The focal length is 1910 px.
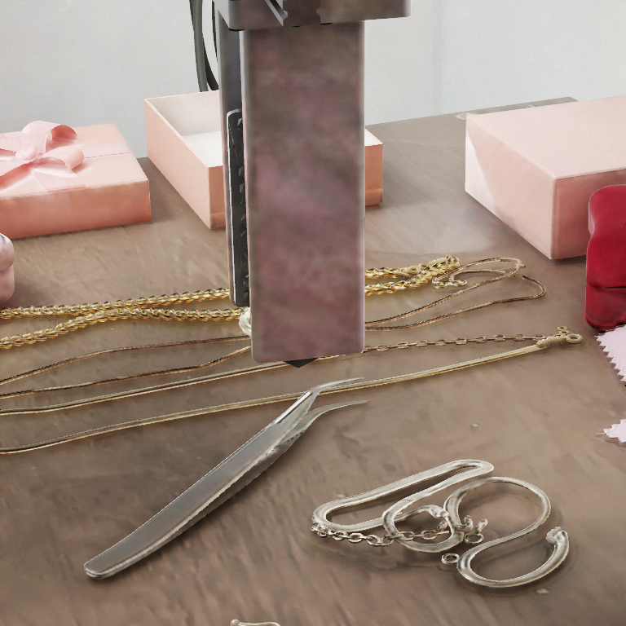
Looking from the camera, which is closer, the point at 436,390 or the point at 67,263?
the point at 436,390

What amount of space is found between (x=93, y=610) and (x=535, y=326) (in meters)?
0.20

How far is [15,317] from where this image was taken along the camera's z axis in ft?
2.02

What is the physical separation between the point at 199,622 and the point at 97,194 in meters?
0.26

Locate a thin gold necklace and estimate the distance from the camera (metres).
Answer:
(444, 283), 0.629 metres

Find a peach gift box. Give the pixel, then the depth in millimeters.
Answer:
[49, 178], 686 millimeters

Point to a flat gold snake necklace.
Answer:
[574,338]

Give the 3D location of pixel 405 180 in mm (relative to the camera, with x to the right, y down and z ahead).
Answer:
(35, -50, 725)

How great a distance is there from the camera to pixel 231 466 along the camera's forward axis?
0.51m

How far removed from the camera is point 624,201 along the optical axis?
609 millimetres

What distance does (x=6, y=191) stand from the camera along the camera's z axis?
67.7 centimetres

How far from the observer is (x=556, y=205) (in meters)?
0.64

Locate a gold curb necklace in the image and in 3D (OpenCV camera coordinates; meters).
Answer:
(50, 332), at (-0.083, 0.006, 0.600)

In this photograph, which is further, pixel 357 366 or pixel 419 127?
pixel 419 127

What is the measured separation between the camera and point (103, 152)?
28.04 inches

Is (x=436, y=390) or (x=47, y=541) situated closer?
(x=47, y=541)

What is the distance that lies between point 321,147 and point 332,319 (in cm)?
4.3

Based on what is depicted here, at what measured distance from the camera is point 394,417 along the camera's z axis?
54.4cm

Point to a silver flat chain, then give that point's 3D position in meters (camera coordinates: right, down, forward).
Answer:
(558, 553), at (0.061, 0.059, 0.470)

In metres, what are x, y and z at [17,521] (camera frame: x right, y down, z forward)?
(-0.077, 0.054, 0.496)

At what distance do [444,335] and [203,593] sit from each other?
0.16 meters

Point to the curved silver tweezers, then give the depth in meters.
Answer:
[244, 471], 0.507 meters

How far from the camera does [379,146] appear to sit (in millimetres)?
690
